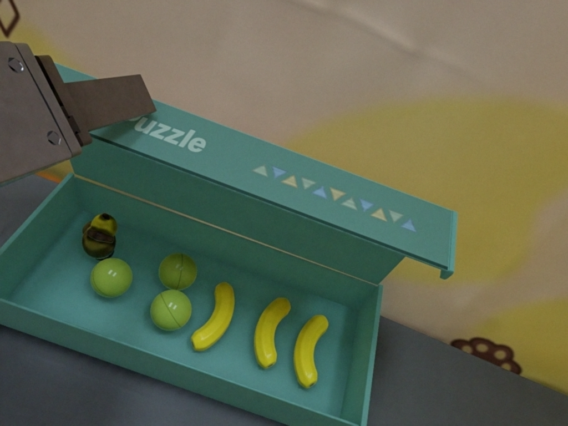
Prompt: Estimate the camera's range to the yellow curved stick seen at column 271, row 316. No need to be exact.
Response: Approximately 38 cm.

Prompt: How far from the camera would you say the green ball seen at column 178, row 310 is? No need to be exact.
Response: About 35 cm from the camera.

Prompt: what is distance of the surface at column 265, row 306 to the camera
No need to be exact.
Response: That's 41 cm.

